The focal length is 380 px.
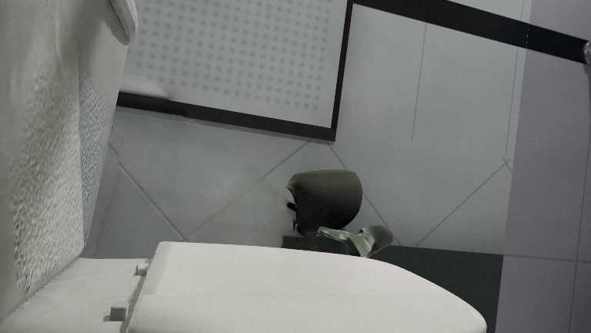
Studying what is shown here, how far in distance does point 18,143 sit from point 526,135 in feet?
3.939

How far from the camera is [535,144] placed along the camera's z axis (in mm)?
1101

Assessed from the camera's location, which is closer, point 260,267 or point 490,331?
point 260,267

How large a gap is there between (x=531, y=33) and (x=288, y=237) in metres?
0.920

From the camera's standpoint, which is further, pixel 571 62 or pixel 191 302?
pixel 571 62

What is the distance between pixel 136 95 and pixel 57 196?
489 millimetres

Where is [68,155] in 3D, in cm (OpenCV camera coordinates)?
(-23.5, -1.2, 38.9)

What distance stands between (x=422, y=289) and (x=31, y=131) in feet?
1.499

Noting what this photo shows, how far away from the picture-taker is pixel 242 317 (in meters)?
0.318

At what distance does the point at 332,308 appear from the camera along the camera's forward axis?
367mm

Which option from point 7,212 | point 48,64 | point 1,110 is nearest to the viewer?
point 1,110

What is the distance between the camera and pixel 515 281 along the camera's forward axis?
3.566 feet

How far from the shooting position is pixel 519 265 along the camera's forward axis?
1.089 m

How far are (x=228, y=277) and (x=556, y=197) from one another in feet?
3.627

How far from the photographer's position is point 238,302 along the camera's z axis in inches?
13.84

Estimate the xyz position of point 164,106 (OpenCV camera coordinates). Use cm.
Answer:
(-29.1, -13.2, 83.2)

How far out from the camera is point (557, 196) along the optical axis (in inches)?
44.27

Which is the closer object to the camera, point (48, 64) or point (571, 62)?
point (48, 64)

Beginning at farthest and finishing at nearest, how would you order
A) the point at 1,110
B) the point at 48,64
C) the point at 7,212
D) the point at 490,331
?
the point at 490,331 > the point at 48,64 > the point at 7,212 > the point at 1,110

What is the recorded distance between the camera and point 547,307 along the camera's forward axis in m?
1.118

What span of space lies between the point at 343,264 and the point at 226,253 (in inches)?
7.01

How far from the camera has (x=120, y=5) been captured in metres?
0.441

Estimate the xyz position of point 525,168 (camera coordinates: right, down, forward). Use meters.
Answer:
(0.671, 0.006, 1.093)
